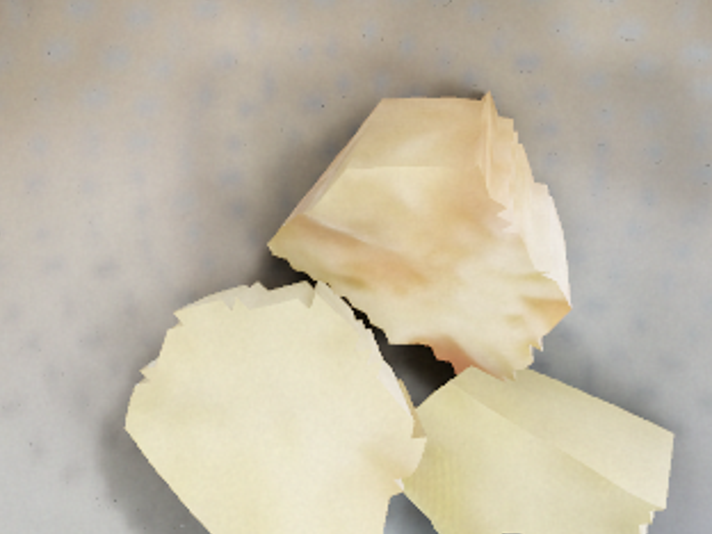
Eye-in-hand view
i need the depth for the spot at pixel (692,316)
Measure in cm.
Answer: Approximately 23.8 cm
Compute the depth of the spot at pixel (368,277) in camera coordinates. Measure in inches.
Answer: Approximately 9.1 in
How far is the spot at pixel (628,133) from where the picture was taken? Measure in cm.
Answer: Approximately 22.8 cm
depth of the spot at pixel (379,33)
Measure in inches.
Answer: Approximately 8.5 in
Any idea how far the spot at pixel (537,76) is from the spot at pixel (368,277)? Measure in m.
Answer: Approximately 0.074 m
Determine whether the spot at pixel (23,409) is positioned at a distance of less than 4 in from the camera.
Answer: No
